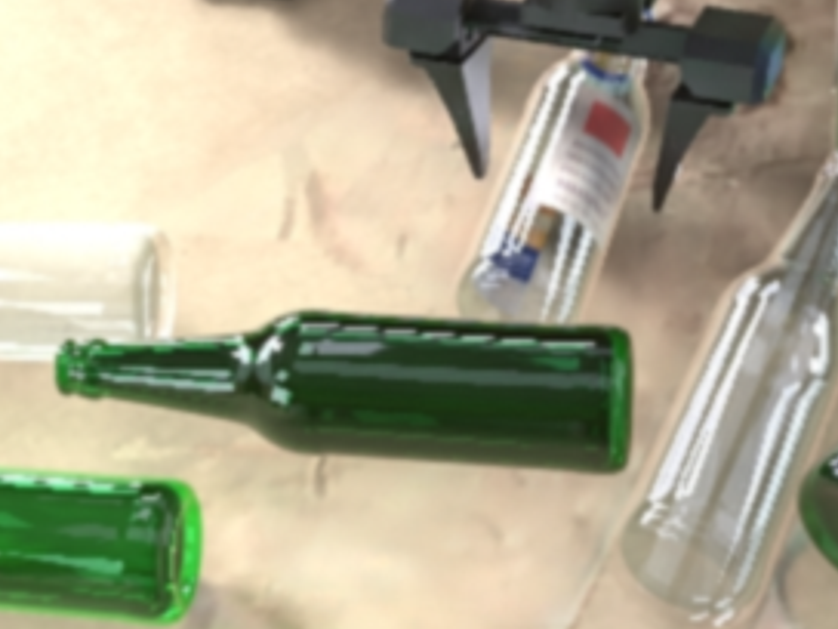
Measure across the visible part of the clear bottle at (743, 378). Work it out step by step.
True span ~ 6.1 cm
Edges: (693, 359), (831, 412)
Apparent span = sqrt((831 - 693)**2 + (412 - 359)**2) = 148 px
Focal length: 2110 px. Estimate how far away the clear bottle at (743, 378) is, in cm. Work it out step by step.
Depth = focal length * true span / apparent span = 2110 * 6.1 / 148 = 87.0 cm
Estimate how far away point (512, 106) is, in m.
1.145
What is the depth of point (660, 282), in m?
1.026
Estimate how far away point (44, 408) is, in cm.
101.4
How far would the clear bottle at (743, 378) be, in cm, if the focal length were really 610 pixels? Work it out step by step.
Depth = focal length * true span / apparent span = 610 * 6.1 / 148 = 25.1 cm
